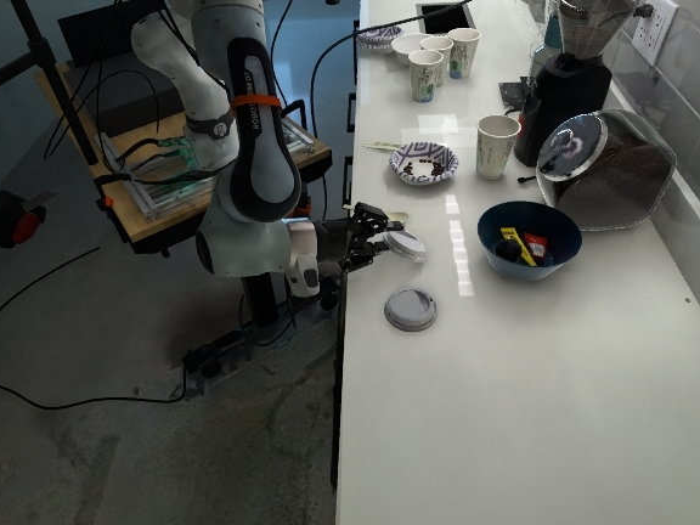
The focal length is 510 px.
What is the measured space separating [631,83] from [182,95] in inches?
39.60

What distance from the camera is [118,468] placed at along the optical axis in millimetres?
1588

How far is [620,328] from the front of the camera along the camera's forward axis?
0.842 m

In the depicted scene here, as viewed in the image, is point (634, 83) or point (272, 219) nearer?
point (272, 219)

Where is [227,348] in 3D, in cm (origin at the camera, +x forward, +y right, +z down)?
(173.2, -42.5, 29.6)

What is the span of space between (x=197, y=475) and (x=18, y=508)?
0.551 meters

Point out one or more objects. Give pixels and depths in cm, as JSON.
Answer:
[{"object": "dark blue bowl", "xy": [501, 216], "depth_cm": 97.7}, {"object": "coffee bean jar", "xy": [632, 187], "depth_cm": 91.9}, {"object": "white coffee lid", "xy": [411, 248], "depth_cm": 91.9}, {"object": "white paper cup", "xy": [496, 134], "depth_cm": 112.7}, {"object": "black coffee grinder", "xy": [573, 83], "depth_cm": 101.3}]

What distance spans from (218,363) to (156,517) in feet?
1.683

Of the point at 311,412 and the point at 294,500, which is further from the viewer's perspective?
the point at 311,412

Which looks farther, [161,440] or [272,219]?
[161,440]

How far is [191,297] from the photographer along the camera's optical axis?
6.875 ft

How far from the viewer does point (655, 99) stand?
1.034m

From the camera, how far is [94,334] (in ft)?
6.461

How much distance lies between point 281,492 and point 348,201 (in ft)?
2.997

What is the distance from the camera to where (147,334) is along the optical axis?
1962 millimetres

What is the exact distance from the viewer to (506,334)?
839 mm

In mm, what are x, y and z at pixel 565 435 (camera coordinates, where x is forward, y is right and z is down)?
(717, 296, 239)

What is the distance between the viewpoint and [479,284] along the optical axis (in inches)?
36.10
